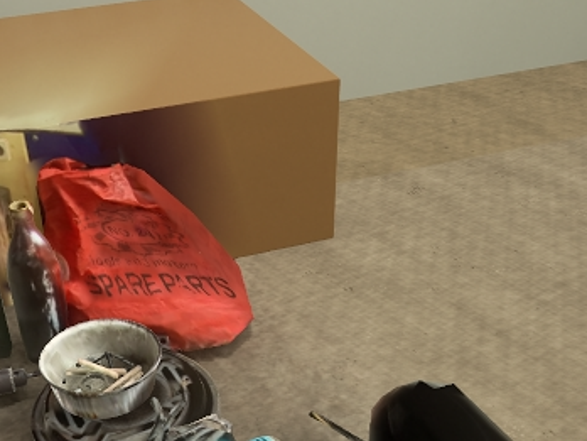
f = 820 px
Q1. How far off is the dark glass bottle at (37,283) from whoever took this picture? Measure in inches.
A1. 44.4

Q2. What is the depth value of the surface at (100,423)? Measure in inches.
A2. 40.9

Q3. Need the farther of the surface at (145,381) and the surface at (135,279) from the camera.
A3. surface at (135,279)

Q4. If I drew a straight line from the dark glass bottle at (37,283) to the surface at (17,255), how long would it be? Measure in inches.
A4. 1.8

Q5. Range to the surface at (118,266)? Measure in inches.
A5. 48.4

Q6. Find the depth of the surface at (110,345). Measure in inches.
A6. 45.5

Q7. What's the distance from my viewpoint to the surface at (118,311)? Measure in inches.
A7. 47.2

